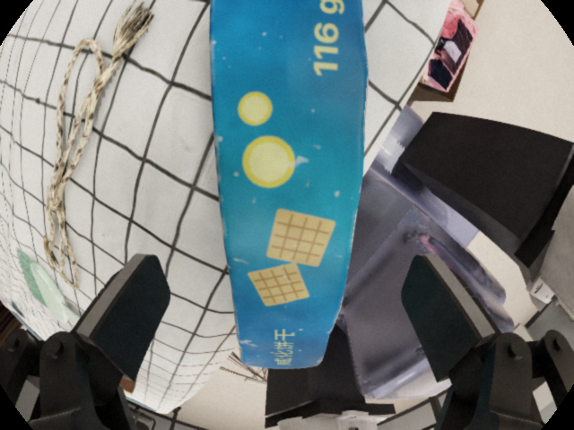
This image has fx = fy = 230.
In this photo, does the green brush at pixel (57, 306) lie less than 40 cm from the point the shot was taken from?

yes

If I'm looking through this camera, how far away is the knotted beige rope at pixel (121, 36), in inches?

about 2.9 in

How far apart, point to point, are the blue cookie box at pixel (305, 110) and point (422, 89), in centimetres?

about 63.1 cm

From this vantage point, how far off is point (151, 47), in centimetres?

about 8.8 cm

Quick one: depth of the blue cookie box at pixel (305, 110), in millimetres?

about 62 mm

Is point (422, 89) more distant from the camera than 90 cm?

no

